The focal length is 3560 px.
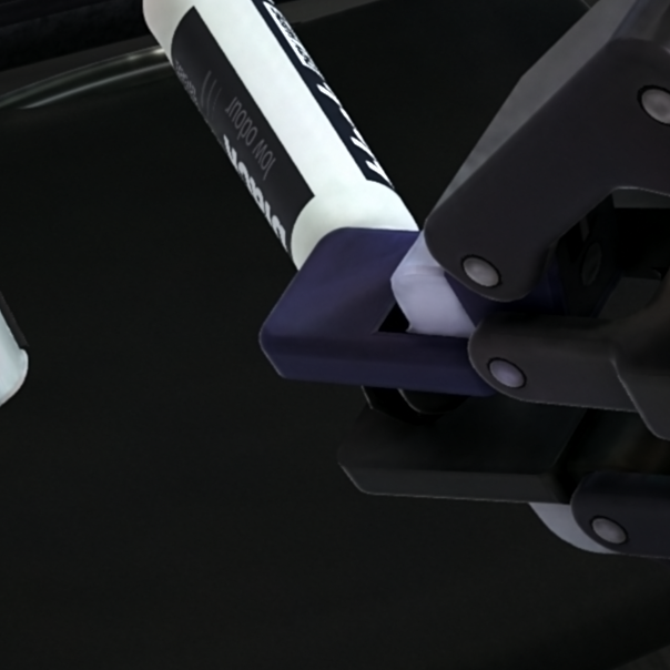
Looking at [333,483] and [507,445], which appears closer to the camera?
[507,445]

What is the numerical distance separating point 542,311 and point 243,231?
1.201 m

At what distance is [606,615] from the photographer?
57.83 inches

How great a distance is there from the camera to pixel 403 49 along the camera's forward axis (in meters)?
1.723

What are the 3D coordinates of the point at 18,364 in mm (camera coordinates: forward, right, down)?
(563, -50, 5)

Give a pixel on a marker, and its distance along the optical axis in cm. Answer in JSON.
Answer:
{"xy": [255, 44], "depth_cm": 52.2}

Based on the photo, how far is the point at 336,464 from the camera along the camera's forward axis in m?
1.509

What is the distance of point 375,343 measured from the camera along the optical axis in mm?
444

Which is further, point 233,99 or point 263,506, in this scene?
point 263,506

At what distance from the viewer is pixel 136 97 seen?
1.689m

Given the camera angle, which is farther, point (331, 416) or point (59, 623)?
point (331, 416)

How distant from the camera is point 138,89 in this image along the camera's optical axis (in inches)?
66.72

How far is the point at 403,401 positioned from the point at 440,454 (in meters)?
0.011

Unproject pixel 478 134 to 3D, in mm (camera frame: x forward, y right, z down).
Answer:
(1676, 67, -94)

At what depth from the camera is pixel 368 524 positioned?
4.870 ft

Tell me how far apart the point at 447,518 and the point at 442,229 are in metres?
1.087

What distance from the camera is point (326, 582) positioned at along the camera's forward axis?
145.5 cm

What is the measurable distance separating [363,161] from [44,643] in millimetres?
928
